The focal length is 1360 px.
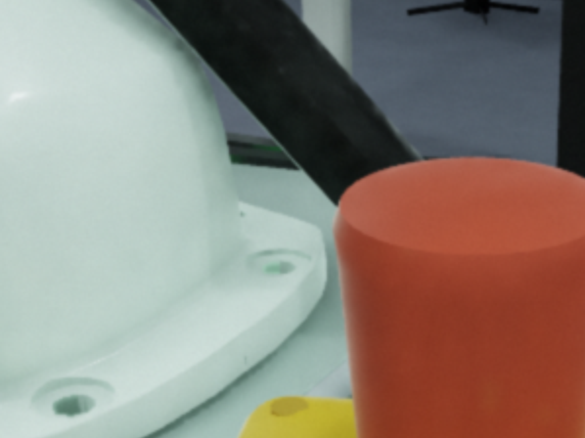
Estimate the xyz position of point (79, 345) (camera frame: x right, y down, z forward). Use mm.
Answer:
(-46, 28, 302)

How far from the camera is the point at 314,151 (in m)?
0.339

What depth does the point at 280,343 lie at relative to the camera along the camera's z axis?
1.082 ft

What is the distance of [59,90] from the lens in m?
0.302

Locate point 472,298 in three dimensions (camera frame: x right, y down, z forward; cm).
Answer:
(2.0, 0.9, 14.8)

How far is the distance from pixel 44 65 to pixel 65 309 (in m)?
0.053

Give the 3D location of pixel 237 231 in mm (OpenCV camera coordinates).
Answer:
(-14, 3, 354)

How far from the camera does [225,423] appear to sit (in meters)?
0.299

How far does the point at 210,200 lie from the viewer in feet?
1.107

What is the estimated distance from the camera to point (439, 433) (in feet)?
0.515

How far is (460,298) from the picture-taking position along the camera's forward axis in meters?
0.148

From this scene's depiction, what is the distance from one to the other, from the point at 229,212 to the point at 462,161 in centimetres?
18.2

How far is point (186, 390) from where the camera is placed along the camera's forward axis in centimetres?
30.0

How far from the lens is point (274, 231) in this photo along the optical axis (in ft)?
1.223

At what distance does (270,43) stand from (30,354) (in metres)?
0.095
